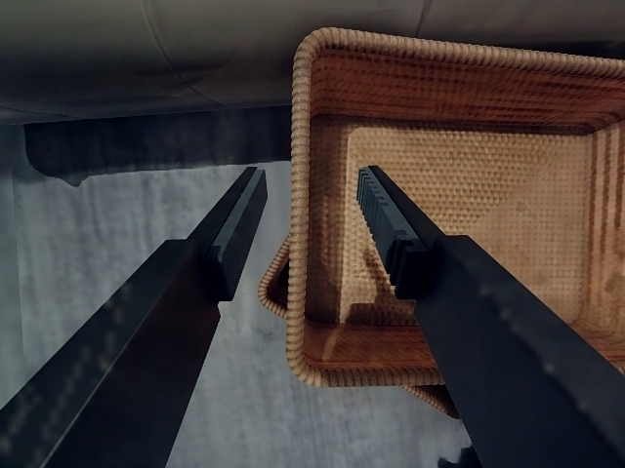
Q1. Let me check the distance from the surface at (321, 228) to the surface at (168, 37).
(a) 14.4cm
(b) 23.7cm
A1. (b) 23.7cm

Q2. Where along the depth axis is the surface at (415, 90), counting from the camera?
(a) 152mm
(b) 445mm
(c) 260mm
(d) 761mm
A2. (c) 260mm

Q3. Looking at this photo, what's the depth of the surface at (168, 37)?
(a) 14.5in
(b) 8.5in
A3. (b) 8.5in

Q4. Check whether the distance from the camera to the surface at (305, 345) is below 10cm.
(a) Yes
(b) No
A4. (b) No

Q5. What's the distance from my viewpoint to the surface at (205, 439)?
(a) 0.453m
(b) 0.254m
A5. (a) 0.453m

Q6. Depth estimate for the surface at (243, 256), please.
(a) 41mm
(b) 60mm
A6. (b) 60mm

